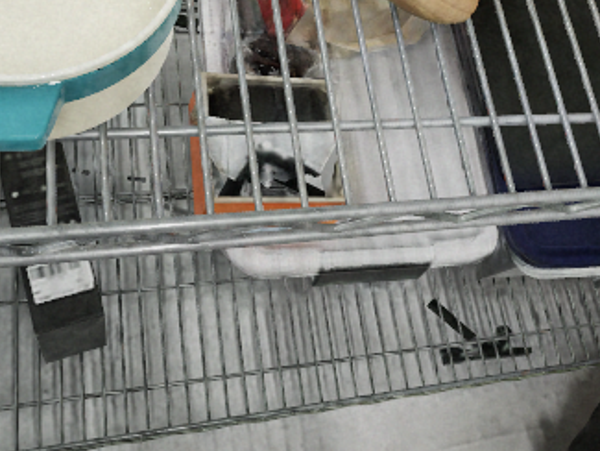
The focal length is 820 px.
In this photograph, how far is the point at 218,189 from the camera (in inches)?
31.07

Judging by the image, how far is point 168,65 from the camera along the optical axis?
1.191 metres

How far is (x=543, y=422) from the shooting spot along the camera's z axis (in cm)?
111.3

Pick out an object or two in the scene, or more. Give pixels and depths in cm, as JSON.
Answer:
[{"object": "long black box", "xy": [74, 294], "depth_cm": 79.1}]

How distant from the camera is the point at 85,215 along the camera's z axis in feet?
3.586

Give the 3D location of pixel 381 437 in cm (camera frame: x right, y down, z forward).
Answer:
(10.5, 26.2, 106.7)

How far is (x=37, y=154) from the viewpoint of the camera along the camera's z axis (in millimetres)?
831

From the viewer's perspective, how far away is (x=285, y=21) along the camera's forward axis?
2.662 feet

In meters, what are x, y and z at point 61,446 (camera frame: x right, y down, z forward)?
(-0.224, 0.208, 0.860)

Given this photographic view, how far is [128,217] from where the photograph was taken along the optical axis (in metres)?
1.103

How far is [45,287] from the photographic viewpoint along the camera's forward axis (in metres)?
0.789

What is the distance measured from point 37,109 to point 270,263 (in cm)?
49.6

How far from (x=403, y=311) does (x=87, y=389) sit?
0.404 metres

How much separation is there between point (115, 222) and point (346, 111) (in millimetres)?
552

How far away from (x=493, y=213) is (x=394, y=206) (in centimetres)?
5.8
